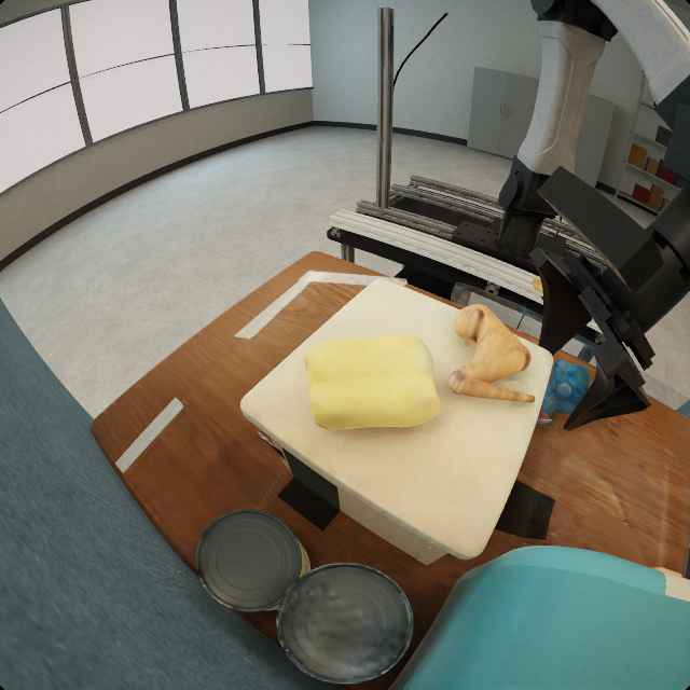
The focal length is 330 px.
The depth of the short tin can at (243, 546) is 7 in.
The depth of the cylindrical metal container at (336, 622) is 5 in.
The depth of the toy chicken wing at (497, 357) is 7 in.
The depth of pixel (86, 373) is 46 in.
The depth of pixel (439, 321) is 9 in.
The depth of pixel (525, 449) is 6 in.
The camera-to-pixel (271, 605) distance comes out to 6 in.
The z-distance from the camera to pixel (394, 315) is 9 in.
